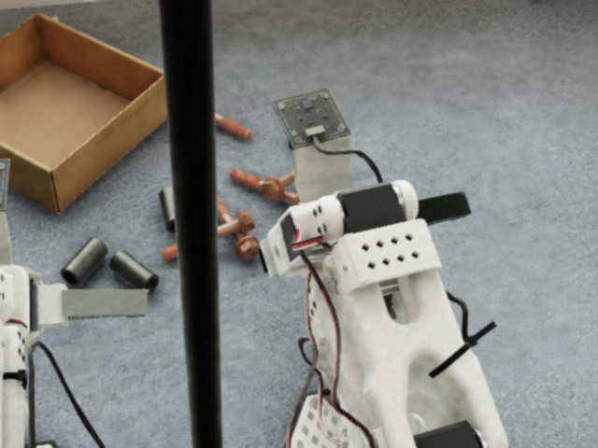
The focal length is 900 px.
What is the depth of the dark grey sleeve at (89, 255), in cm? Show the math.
Real size ≈ 4.0 cm
Edge pixels: (66, 282), (102, 241)
Size in the image = √((102 - 66)² + (282 - 241)²) = 55 px
Distance from the camera = focal length · real size / size in the image = 900 · 4.0 / 55 = 65.5 cm
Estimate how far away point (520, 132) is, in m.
0.811
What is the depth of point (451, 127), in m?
0.810
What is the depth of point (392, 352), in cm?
45.4
